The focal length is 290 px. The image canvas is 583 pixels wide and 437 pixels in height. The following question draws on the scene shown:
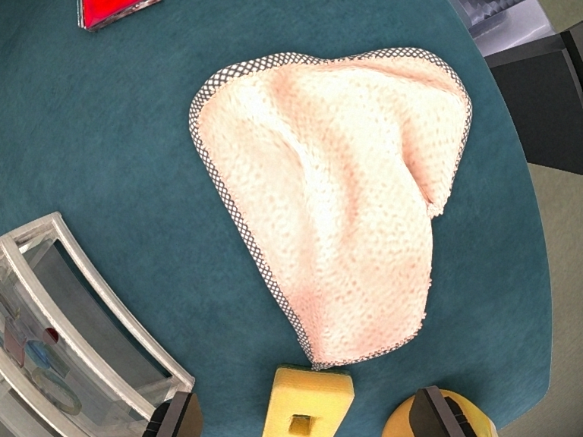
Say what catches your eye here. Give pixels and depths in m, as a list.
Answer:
- pink washcloth [286, 158]: 0.161 m

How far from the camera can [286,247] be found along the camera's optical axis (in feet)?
0.644

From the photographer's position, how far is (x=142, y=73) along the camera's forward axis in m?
0.173

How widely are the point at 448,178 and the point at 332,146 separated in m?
0.084

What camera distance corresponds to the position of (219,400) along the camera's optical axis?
0.260 meters

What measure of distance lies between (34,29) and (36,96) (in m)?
0.072

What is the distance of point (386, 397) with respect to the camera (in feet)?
0.831

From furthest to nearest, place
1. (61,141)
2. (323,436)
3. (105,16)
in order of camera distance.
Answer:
(323,436), (61,141), (105,16)

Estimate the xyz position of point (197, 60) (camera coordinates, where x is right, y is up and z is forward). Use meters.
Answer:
(-0.064, 0.107, 0.171)

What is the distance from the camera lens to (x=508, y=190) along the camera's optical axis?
0.622 feet

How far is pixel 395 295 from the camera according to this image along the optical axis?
0.185 metres

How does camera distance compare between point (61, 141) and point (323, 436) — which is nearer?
point (61, 141)

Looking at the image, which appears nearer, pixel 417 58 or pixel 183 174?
pixel 417 58

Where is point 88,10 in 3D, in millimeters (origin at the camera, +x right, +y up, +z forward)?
(-160, 164, 148)

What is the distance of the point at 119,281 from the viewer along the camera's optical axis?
0.221 metres

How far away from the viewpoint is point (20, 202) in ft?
0.667

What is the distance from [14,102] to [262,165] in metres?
0.263

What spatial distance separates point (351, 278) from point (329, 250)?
0.075 feet
